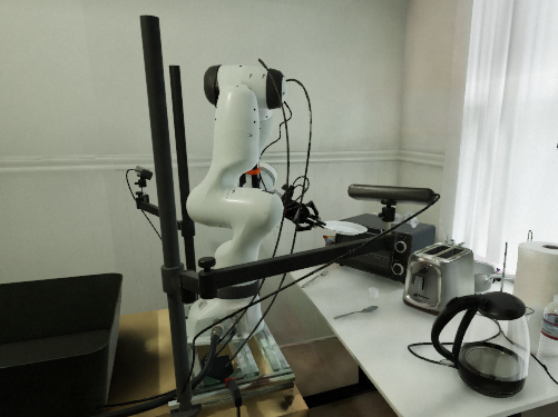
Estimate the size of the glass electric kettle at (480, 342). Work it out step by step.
Physical size ≈ 21.1 cm
Endpoints: (477, 387), (484, 293)
Apparent size = sqrt((484 - 477)^2 + (387 - 293)^2) = 94 px
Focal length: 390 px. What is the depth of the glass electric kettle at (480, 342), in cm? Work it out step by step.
Distance from the camera = focal length * physical size / apparent size = 390 * 21.1 / 94 = 87.5 cm
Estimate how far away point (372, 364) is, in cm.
100.2
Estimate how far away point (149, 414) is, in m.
0.828
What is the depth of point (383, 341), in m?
1.108
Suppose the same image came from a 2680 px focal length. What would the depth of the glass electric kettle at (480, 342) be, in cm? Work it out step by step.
Distance from the camera = focal length * physical size / apparent size = 2680 * 21.1 / 94 = 601.6 cm
